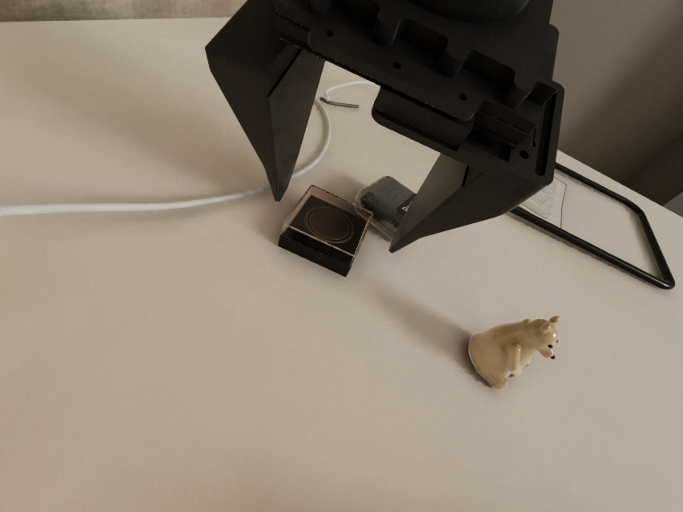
**Could you figure out which of the white cable @ (8, 211) and the beige bear figurine @ (496, 363) is farther away?**
The beige bear figurine

**Compute the depth of the black case @ (325, 214) in camera coordinates.**
17.1 centimetres

**distance camera pixel (496, 10)**
8.4 centimetres

**Q: distance between the black case @ (325, 214) and the beige bear figurine @ (496, 363)?**
11.4 centimetres

